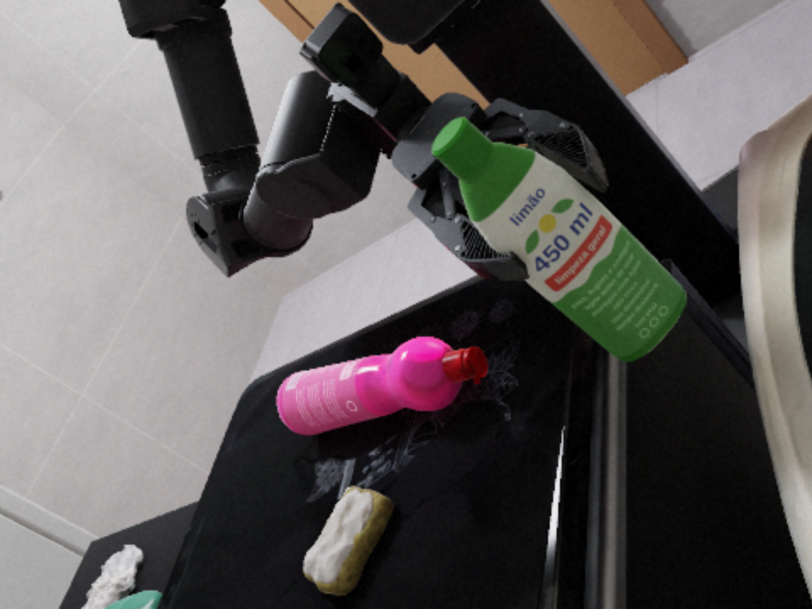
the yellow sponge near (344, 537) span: 95 millimeters
